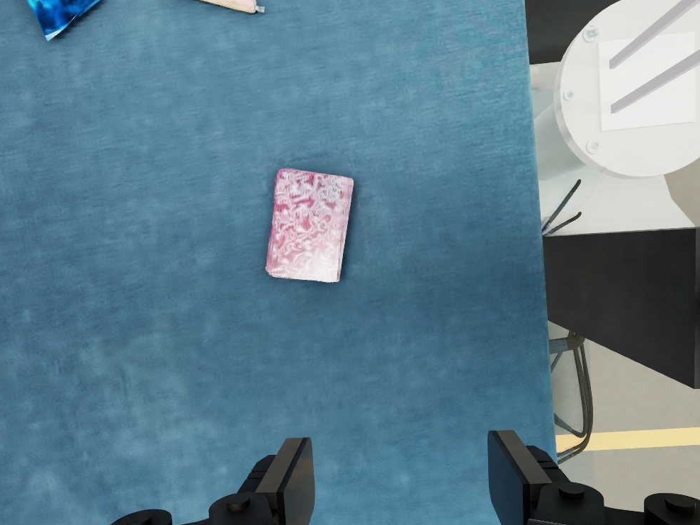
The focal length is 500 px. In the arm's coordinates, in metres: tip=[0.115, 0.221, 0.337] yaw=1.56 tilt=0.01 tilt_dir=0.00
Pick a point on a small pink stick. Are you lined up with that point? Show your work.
Small pink stick: at (234, 0)
Going straight down, the gripper lands at: (392, 319)
Gap right in the image ~ -0.114 m
Gap up in the image ~ 0.266 m
Image right, in the arm's axes = (cos(yaw), sin(yaw)) = (cos(1.56), sin(1.56)) = (0.011, 1.000)
Image up, in the arm's axes = (-sin(yaw), cos(yaw)) = (-1.000, 0.011)
Move = gap right * image right + gap up * image up = -0.114 * (0.011, 1.000) + 0.266 * (-1.000, 0.011) = (-0.267, -0.111) m
Target = tip + move = (0.115, 0.221) + (-0.267, -0.111) = (-0.152, 0.110) m
Distance to move = sqrt((-0.267)**2 + (-0.111)**2) = 0.289 m
Lined up (within 0.02 m)? 0.289 >= 0.02, so no
